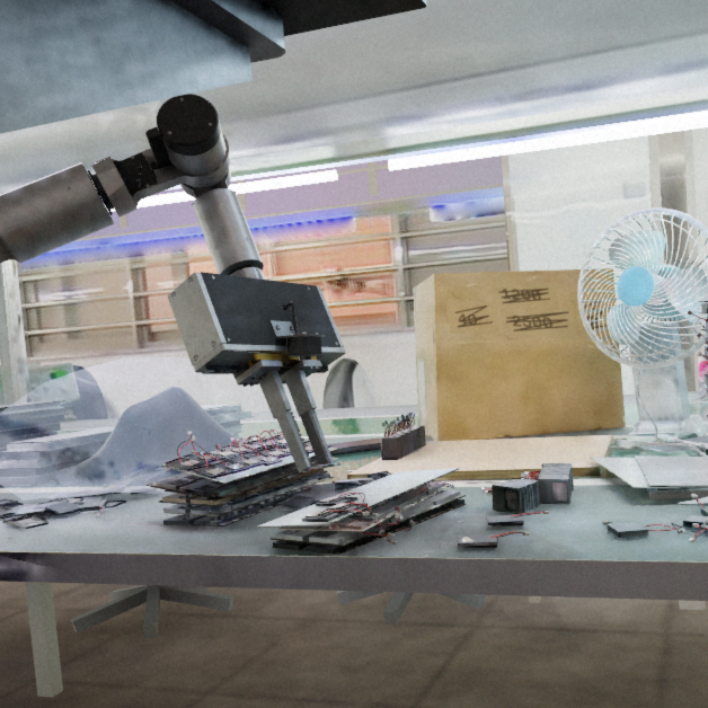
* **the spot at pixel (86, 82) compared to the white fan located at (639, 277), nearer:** The spot at pixel (86, 82)
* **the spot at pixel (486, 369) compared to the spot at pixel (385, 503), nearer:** The spot at pixel (385, 503)
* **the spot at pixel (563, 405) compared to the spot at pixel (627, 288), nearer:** The spot at pixel (627, 288)
